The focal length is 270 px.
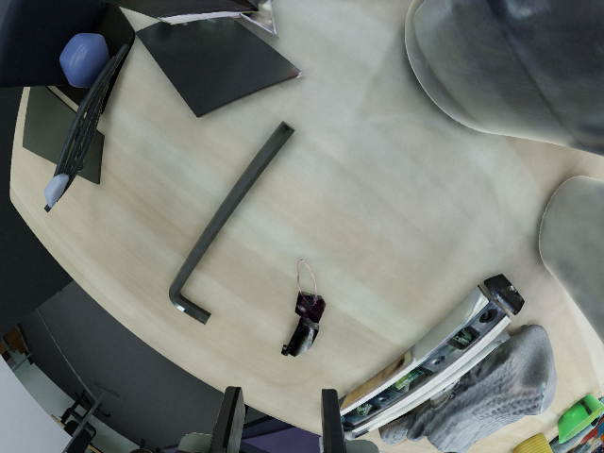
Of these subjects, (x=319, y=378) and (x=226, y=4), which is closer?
(x=226, y=4)

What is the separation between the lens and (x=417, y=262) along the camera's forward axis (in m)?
0.160

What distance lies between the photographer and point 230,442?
7.3cm

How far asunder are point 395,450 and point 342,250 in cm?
34.5

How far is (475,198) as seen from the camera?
140 millimetres

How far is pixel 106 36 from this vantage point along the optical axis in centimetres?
12.0

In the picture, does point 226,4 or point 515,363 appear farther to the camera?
point 515,363

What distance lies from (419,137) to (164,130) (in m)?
0.155

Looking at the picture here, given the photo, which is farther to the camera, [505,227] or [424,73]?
[505,227]

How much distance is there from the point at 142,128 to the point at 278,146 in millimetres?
99

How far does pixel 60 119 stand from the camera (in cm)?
14.7

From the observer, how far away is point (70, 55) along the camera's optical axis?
0.095 meters

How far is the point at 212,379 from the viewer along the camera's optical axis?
0.236 m

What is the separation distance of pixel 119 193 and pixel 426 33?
0.216 m

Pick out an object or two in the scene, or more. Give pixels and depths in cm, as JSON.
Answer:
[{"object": "grey cloth", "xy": [529, 385], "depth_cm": 13.0}, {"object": "dark grey hex key", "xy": [248, 183], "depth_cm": 14.4}, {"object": "spirit level", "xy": [471, 313], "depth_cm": 15.0}]

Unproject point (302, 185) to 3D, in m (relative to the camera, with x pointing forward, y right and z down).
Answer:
(0.152, 0.000, -0.024)

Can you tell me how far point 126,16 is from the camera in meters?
0.118

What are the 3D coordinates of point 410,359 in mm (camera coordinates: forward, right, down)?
(178, 84, 104)
